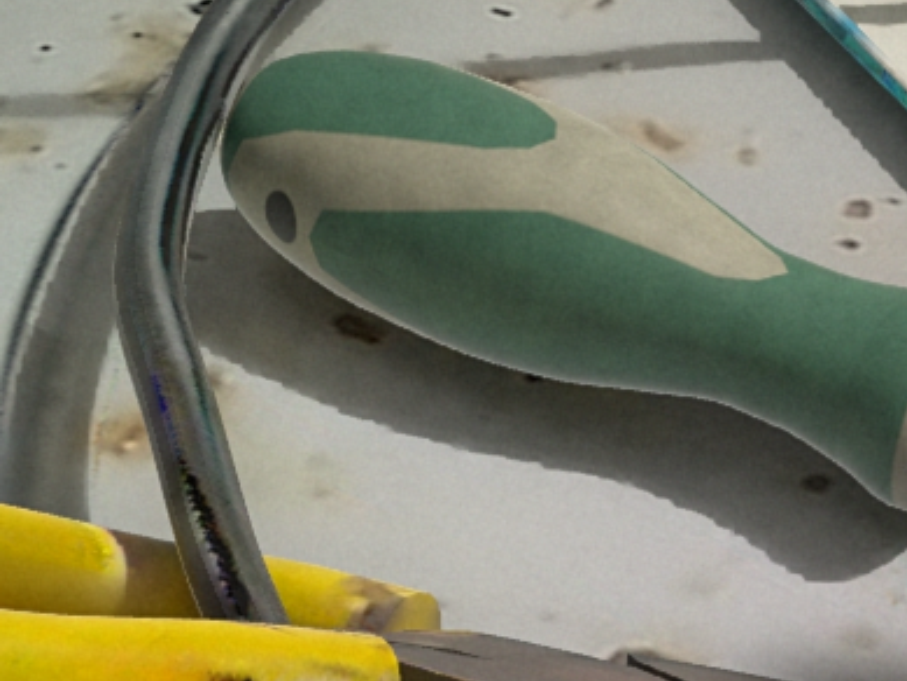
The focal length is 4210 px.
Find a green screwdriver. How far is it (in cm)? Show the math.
Location: (404, 145)
Opposite edges: (566, 382), (661, 161)
Span in pixels = √((661 − 566)² + (382 − 161)²) = 241 px
Physical span ≈ 2.8 cm
Depth = focal length × physical span / span in pixels = 4210 × 2.8 / 241 = 48.9 cm
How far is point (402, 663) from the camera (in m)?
0.413
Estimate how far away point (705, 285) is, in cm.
47.5
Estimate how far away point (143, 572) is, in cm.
44.1
